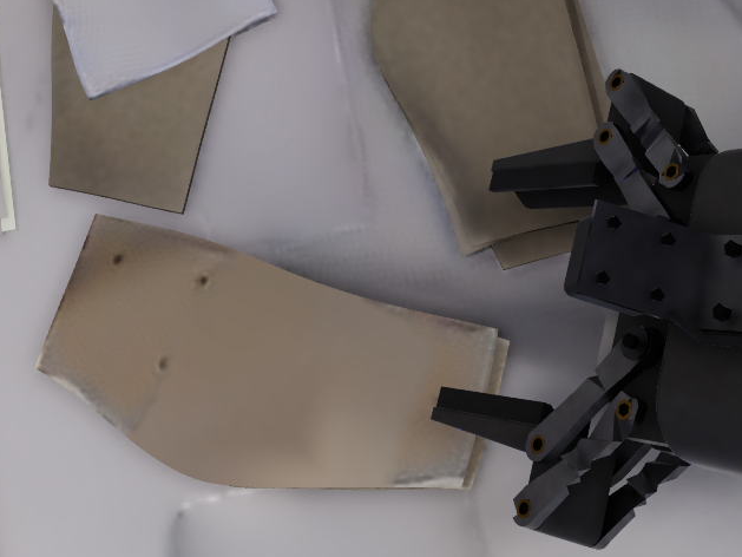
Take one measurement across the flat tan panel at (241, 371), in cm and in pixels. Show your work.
Physical size ≈ 19.1 cm
Edge pixels: (55, 314), (473, 443)
Size in the image = √((473 - 55)² + (443 - 314)²) = 437 px
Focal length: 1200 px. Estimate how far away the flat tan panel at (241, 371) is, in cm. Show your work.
Distance from the camera = focal length · physical size / size in the image = 1200 · 19.1 / 437 = 52.4 cm
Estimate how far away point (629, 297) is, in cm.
33.1
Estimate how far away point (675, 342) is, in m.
0.340
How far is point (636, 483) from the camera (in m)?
0.374
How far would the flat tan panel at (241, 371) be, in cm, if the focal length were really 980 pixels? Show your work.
Distance from the camera = focal length · physical size / size in the image = 980 · 19.1 / 437 = 42.8 cm
